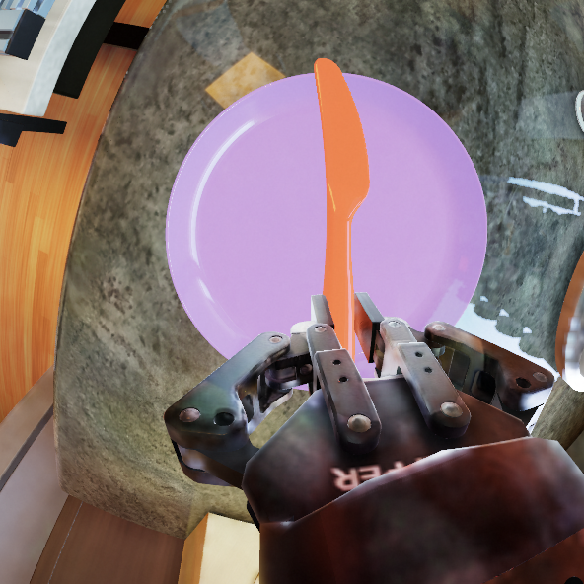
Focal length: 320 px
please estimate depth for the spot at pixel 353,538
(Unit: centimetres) 3.4 centimetres.
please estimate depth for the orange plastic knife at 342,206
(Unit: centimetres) 14.9 centimetres.
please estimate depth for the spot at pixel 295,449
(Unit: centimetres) 7.3 centimetres.
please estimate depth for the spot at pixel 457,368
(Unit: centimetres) 12.1 centimetres.
